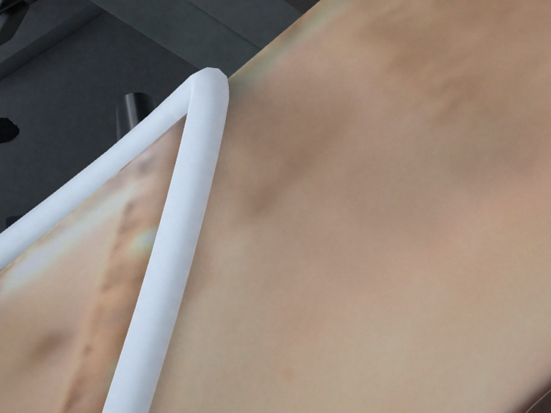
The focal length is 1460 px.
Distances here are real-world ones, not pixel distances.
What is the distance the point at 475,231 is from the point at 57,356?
0.062m

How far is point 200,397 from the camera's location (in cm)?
19.3

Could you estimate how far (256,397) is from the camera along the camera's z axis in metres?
0.194

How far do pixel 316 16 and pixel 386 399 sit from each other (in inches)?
2.63

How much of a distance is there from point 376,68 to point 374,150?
0.62 inches

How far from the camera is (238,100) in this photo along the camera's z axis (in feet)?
0.724

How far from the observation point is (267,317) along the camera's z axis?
0.201 meters

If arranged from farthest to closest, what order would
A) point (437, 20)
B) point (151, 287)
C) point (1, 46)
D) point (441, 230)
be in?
point (1, 46) → point (437, 20) → point (441, 230) → point (151, 287)

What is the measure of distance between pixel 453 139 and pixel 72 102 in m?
0.440

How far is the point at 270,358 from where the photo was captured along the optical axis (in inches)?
7.76

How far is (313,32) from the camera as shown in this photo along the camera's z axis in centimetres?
22.9

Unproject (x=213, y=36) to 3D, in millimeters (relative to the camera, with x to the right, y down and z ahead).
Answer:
(-18, -49, 418)

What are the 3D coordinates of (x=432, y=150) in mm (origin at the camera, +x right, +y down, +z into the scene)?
(24, -8, 218)

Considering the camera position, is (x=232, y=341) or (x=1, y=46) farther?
(x=1, y=46)

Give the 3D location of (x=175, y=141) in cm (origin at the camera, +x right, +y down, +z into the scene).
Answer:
(-1.5, -1.0, 21.6)

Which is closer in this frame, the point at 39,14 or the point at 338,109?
the point at 338,109

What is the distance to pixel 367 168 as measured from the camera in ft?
0.707

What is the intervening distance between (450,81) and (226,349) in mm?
59

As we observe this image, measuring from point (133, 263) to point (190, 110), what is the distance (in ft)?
0.078

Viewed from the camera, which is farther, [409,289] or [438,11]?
[438,11]

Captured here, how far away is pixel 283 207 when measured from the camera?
0.211 m

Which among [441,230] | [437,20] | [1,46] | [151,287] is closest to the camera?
[151,287]

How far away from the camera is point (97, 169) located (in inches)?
9.79
